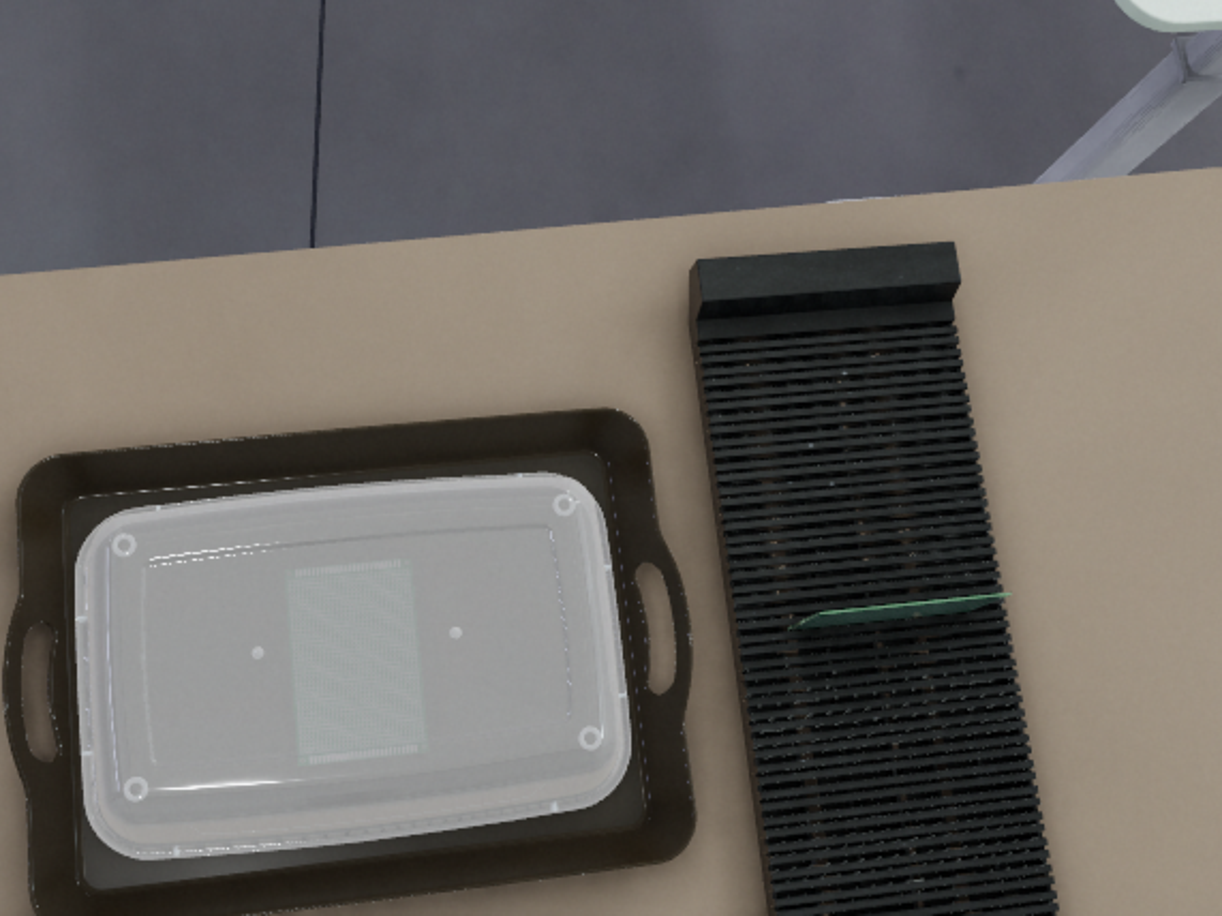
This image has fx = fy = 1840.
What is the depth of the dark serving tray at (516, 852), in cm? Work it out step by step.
Real span ≈ 28.4 cm
Opposite edges: (326, 430), (368, 900)
Span in pixels = √((368 − 326)² + (900 − 430)²) = 472 px
Depth = focal length × real span ÷ span in pixels = 1840 × 28.4 ÷ 472 = 110.7 cm
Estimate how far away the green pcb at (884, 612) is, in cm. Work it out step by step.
Real span ≈ 12.6 cm
Opposite edges: (800, 621), (996, 601)
Span in pixels = √((996 − 800)² + (621 − 601)²) = 197 px
Depth = focal length × real span ÷ span in pixels = 1840 × 12.6 ÷ 197 = 117.7 cm
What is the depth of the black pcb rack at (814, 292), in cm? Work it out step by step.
Real span ≈ 17.7 cm
Opposite edges: (727, 607), (994, 571)
Span in pixels = √((994 − 727)² + (607 − 571)²) = 269 px
Depth = focal length × real span ÷ span in pixels = 1840 × 17.7 ÷ 269 = 121.1 cm
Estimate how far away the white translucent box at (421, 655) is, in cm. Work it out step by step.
Real span ≈ 30.8 cm
Opposite edges: (77, 690), (620, 636)
Span in pixels = √((620 − 77)² + (690 − 636)²) = 546 px
Depth = focal length × real span ÷ span in pixels = 1840 × 30.8 ÷ 546 = 103.8 cm
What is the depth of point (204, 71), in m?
2.191
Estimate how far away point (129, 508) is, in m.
1.152
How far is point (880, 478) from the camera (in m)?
1.199
